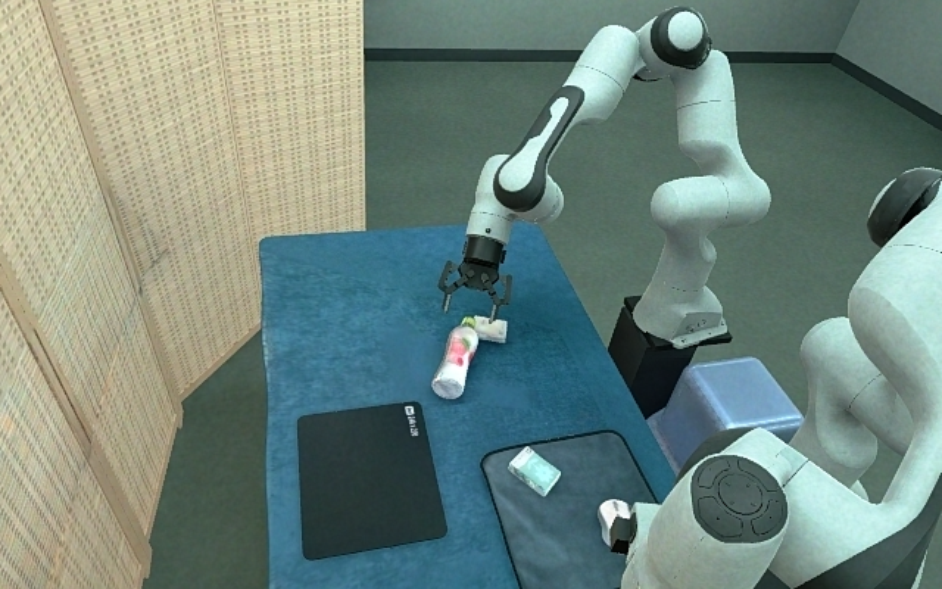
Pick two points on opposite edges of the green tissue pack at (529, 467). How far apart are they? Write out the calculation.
Real size ≈ 8.5 cm
Endpoints: (515, 456), (553, 485)
Size in pixels = √((553 - 515)² + (485 - 456)²) = 48 px
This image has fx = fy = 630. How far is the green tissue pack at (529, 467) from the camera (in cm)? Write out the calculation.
Distance from the camera = focal length · real size / size in pixels = 630 · 8.5 / 48 = 111.6 cm
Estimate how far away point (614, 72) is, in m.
1.195
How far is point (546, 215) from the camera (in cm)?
122.7
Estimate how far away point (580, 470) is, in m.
1.176
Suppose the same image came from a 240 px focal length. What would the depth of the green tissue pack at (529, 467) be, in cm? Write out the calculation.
Distance from the camera = focal length · real size / size in pixels = 240 · 8.5 / 48 = 42.5 cm
